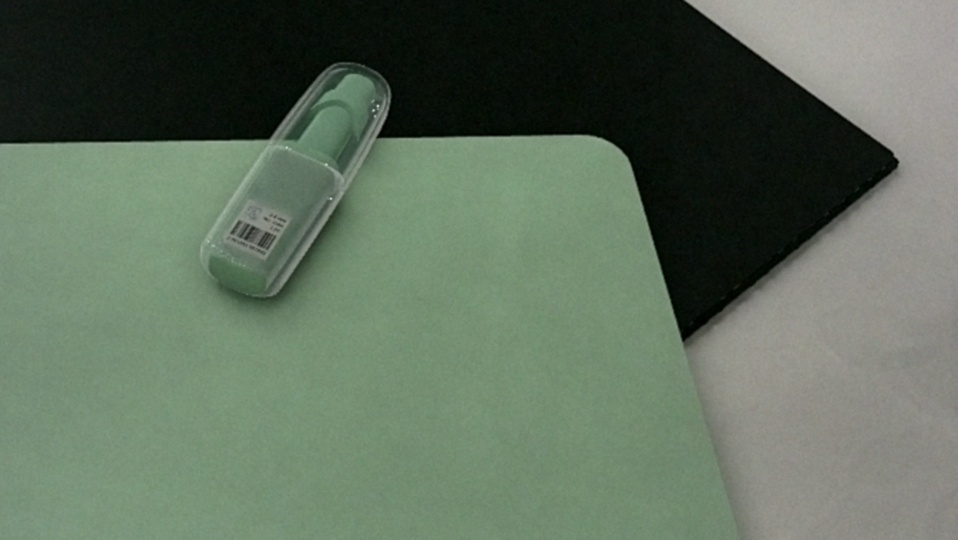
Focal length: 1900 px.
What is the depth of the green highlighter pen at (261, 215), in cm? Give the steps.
True span ≈ 2.5 cm
Edge pixels: (232, 195), (308, 247)
Span in pixels = √((308 − 232)² + (247 − 195)²) = 92 px
Distance from the camera = focal length × true span ÷ span in pixels = 1900 × 2.5 ÷ 92 = 51.6 cm
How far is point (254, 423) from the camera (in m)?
0.490
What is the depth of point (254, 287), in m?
0.512
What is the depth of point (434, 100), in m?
0.579
